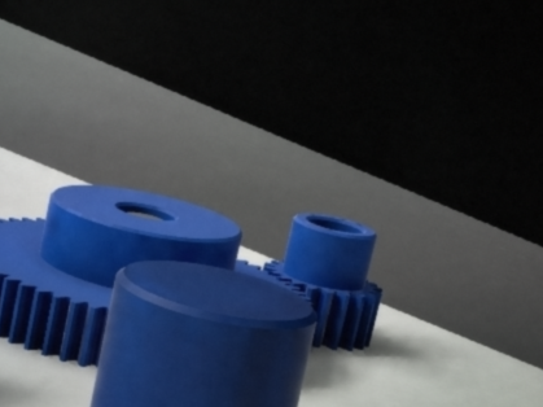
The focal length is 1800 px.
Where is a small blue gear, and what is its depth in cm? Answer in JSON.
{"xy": [325, 262], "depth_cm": 32.4}
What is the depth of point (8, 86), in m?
0.593
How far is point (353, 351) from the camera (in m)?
0.327
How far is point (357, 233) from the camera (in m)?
0.325
